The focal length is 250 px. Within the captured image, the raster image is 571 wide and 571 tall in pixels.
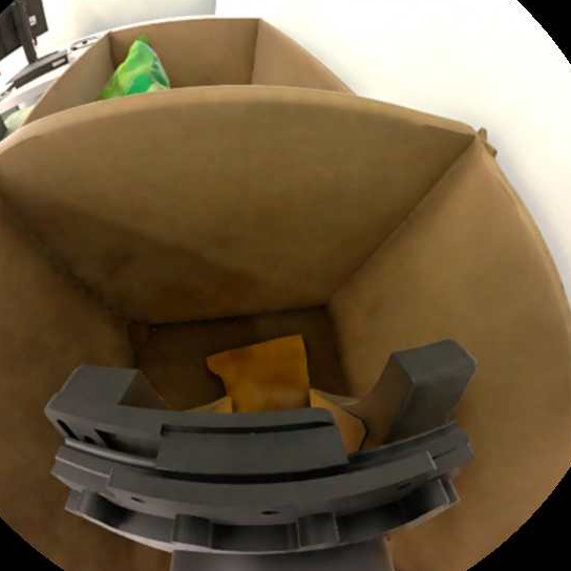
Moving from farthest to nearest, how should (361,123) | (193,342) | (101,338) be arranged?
(193,342) → (101,338) → (361,123)

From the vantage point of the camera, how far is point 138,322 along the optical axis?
6.93 inches

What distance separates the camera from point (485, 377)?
6.9 centimetres

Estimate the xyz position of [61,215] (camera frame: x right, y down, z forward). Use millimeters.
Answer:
(-72, -21, 56)

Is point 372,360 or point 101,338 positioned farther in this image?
point 372,360

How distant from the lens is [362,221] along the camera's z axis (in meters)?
0.104

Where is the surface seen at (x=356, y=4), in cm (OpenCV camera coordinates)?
(5.6, -19.0, 8.9)

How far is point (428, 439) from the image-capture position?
37 millimetres

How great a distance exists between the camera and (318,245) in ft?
0.382

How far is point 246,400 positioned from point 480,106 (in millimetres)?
191

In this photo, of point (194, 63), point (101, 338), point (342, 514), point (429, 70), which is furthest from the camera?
point (194, 63)

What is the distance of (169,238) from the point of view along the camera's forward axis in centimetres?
8.6

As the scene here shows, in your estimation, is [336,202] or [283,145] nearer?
[283,145]

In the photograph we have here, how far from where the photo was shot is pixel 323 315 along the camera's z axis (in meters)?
0.212

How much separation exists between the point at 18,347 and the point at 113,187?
6.6 centimetres

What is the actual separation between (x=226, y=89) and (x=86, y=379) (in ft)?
0.240

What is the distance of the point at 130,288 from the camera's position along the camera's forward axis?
0.377ft

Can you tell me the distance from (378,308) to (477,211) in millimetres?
83

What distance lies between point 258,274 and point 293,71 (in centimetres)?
18.8

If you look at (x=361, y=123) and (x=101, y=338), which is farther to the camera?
(x=101, y=338)

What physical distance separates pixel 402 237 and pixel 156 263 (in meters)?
0.115

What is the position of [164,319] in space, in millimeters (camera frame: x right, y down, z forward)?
(-91, 27, 174)

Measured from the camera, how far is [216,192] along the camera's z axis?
0.232 ft
